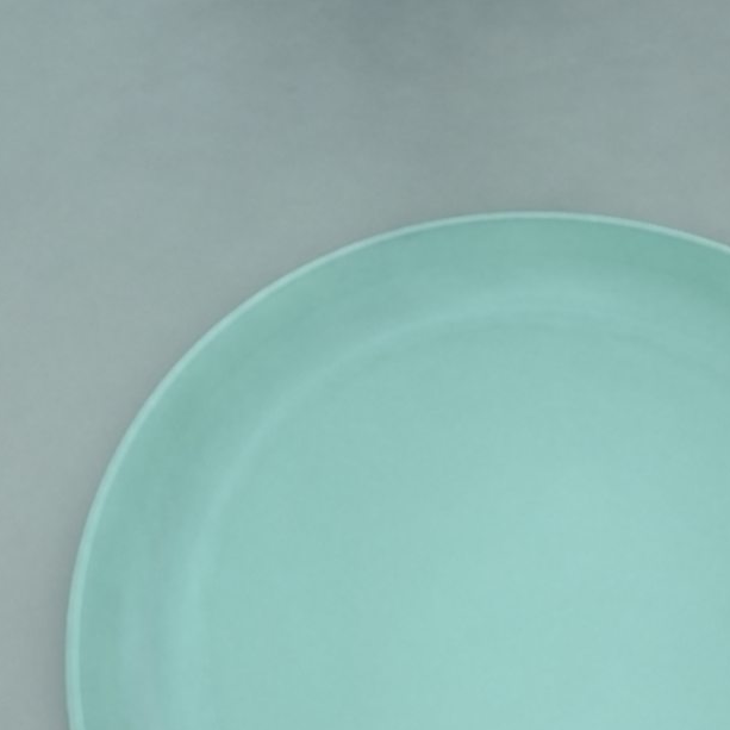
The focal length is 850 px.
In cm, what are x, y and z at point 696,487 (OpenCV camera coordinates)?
(7.5, 2.8, 18.5)

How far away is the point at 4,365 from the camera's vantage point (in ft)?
0.777

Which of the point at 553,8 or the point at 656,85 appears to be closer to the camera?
the point at 656,85

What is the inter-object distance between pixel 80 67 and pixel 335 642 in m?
0.245

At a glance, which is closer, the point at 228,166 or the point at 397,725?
the point at 397,725

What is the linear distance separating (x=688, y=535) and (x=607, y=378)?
45 mm

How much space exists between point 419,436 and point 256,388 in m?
0.040

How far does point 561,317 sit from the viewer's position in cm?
21.9

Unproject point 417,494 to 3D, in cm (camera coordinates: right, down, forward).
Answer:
(1.2, 2.9, 18.8)

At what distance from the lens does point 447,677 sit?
16.2 cm

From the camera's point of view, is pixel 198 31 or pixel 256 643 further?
pixel 198 31

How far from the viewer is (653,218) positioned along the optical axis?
10.42 inches

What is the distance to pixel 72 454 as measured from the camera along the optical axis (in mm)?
218

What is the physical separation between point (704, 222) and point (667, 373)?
0.081 metres

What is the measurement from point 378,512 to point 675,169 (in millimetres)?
169

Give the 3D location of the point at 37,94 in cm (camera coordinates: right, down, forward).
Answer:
(-11.3, -9.3, 31.4)

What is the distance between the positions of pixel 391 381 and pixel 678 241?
81mm

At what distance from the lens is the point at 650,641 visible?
16.3cm

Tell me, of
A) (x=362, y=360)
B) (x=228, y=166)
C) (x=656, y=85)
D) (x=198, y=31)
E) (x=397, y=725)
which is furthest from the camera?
(x=198, y=31)

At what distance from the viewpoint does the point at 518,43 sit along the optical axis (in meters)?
0.329

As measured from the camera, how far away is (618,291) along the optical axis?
0.717ft

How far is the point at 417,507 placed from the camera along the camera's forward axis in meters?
0.186

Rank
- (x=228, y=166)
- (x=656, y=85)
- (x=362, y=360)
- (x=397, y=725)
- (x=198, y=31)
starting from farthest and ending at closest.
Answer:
(x=198, y=31) → (x=656, y=85) → (x=228, y=166) → (x=362, y=360) → (x=397, y=725)
